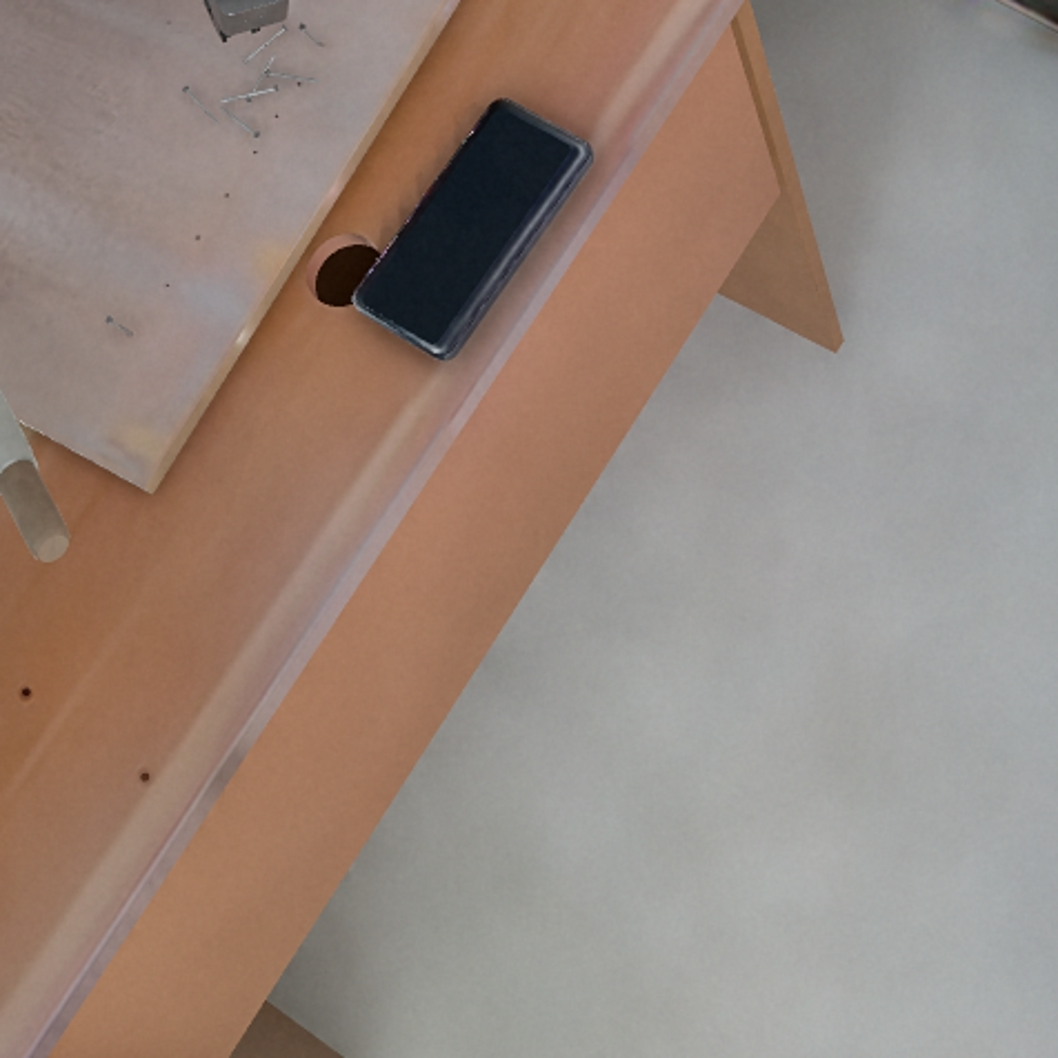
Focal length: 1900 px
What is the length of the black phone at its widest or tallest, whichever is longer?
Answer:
16.4 centimetres
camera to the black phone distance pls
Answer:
117.2 centimetres
